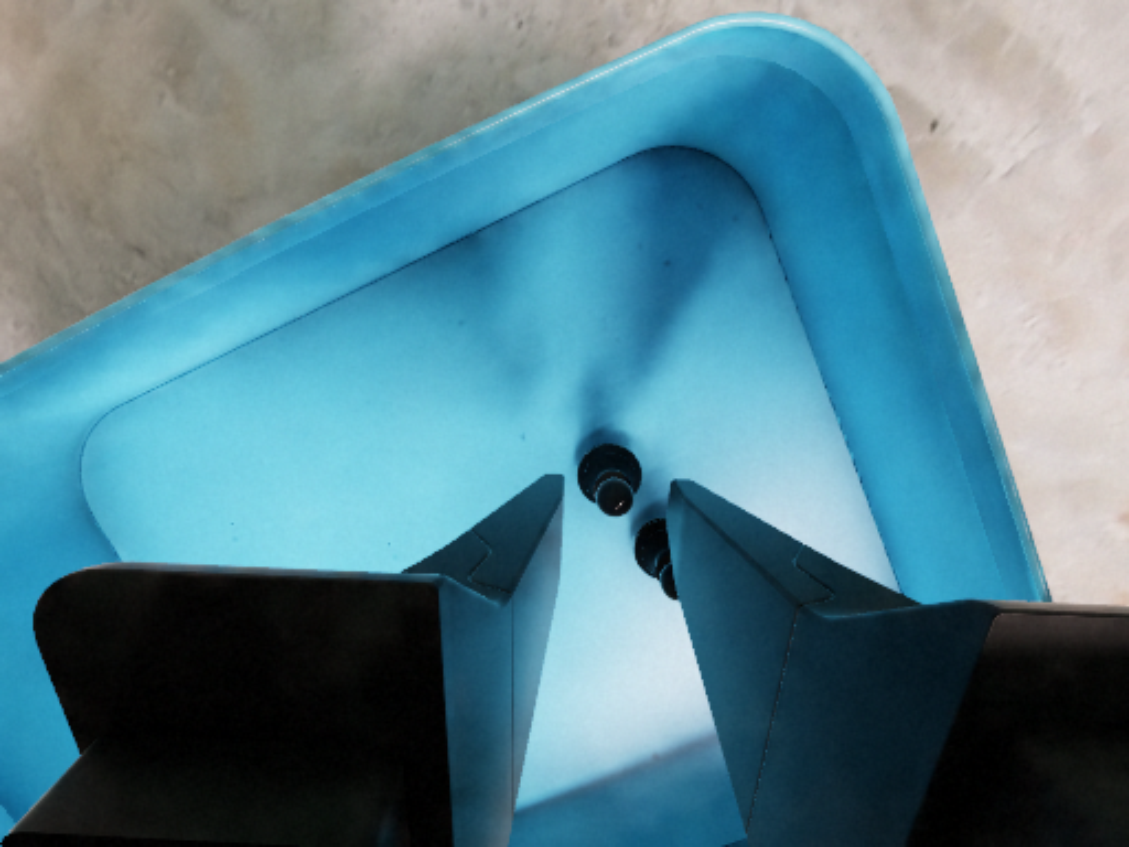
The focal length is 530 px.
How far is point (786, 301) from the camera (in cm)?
12.6
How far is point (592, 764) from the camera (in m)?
0.15
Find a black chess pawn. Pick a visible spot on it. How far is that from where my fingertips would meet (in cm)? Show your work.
Where the fingertips would meet: at (615, 501), depth ≈ 11.1 cm
Black chess pawn: at (614, 492), depth ≈ 11.0 cm
Forward = object depth − fingertip depth = 11.0 − 11.1 = -0.1 cm
Right of the fingertips ≈ 0.0 cm
Down from the fingertips ≈ -0.2 cm
Distance = √(forward² + right² + down²) = √((-0.1)² + 0.0² + (-0.2)²) = 0.2 cm
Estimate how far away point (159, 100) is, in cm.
12.3
